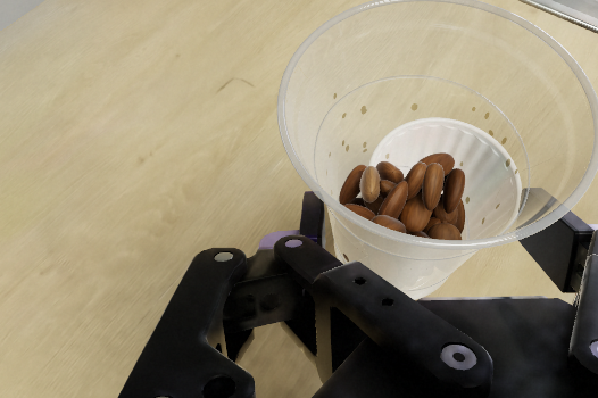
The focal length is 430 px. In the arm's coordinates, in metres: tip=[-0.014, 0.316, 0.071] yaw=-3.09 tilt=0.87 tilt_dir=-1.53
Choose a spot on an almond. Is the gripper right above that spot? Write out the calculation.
Almond: at (418, 204)
Spot straight below the gripper: (405, 230)
Gap right in the image ≈ 0.007 m
Gap up in the image ≈ 0.010 m
Image right, in the arm's axes = (cos(yaw), sin(yaw)) = (cos(-3.09), sin(-3.09)) = (-0.999, -0.052)
Image up, in the arm's axes = (-sin(yaw), cos(yaw)) = (0.052, -0.999)
Move = gap right × image right + gap up × image up = 0.007 × (-0.999, -0.052) + 0.010 × (0.052, -0.999) = (-0.006, -0.010) m
Target = tip + move = (-0.014, 0.316) + (-0.006, -0.010) = (-0.020, 0.306) m
Length of the move = √((-0.006)² + (-0.010)²) = 0.012 m
Lined up (within 0.02 m)? 0.012 < 0.02, so yes
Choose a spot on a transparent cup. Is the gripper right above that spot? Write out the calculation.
Transparent cup: at (493, 113)
Spot straight below the gripper: (405, 230)
Gap right in the image ≈ 0.033 m
Gap up in the image ≈ 0.033 m
Image right, in the arm's axes = (cos(yaw), sin(yaw)) = (cos(-3.09), sin(-3.09)) = (-0.999, -0.052)
Image up, in the arm's axes = (-sin(yaw), cos(yaw)) = (0.052, -0.999)
Move = gap right × image right + gap up × image up = 0.033 × (-0.999, -0.052) + 0.033 × (0.052, -0.999) = (-0.031, -0.035) m
Target = tip + move = (-0.014, 0.316) + (-0.031, -0.035) = (-0.045, 0.281) m
Length of the move = √((-0.031)² + (-0.035)²) = 0.047 m
Lined up (within 0.02 m)? 0.047 ≥ 0.02, so no
